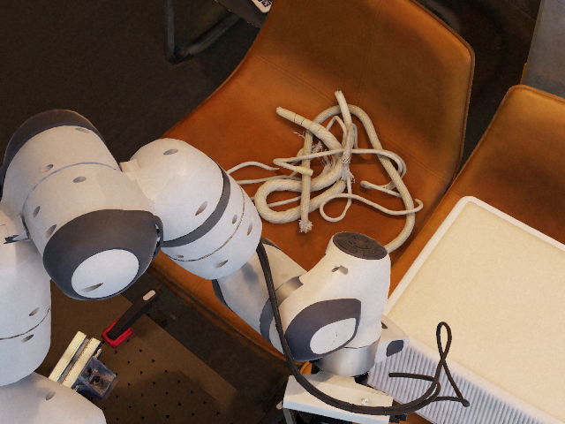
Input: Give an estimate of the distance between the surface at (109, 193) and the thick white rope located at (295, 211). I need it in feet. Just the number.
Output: 3.1
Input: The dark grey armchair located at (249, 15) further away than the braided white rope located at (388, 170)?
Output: yes
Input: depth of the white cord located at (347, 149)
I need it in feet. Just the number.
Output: 8.0
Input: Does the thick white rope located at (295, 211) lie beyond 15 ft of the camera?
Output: no
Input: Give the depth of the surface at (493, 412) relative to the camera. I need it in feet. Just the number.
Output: 6.8
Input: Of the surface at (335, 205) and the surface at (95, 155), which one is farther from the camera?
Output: surface at (335, 205)
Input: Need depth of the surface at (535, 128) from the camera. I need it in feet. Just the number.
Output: 7.3
